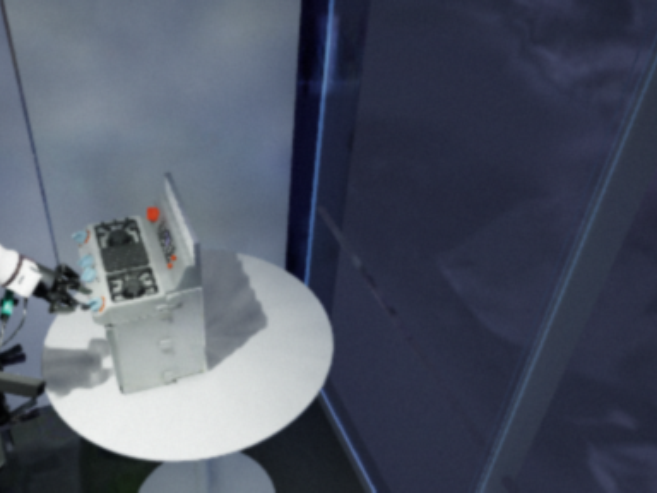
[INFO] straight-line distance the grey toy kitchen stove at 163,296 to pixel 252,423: 0.46 metres.
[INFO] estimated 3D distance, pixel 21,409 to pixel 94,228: 0.55 metres.
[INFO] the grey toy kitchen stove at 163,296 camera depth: 1.85 metres.
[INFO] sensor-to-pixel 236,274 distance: 2.48 metres.
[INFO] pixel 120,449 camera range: 1.89 metres.
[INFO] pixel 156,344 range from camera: 1.95 metres.
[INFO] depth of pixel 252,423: 1.98 metres.
